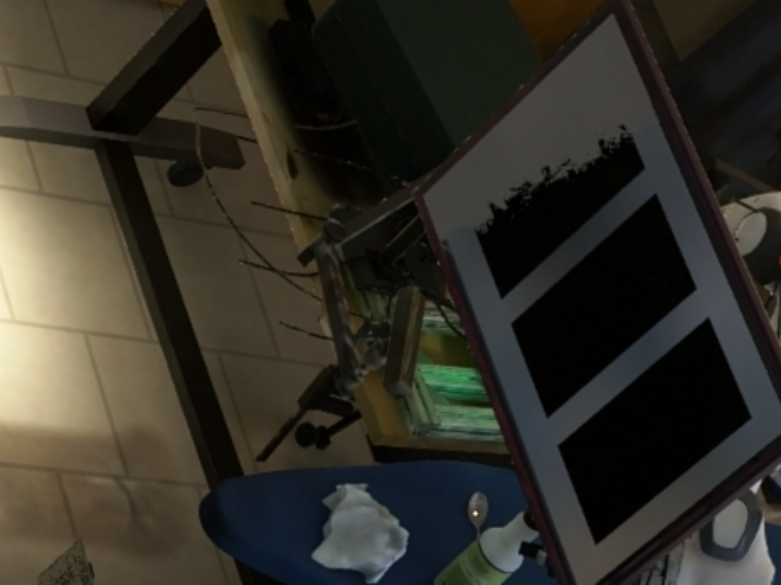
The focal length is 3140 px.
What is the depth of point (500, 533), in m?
4.383
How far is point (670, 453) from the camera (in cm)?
366.6
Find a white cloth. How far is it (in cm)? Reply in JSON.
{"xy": [372, 533], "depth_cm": 437.4}
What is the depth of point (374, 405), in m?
4.807
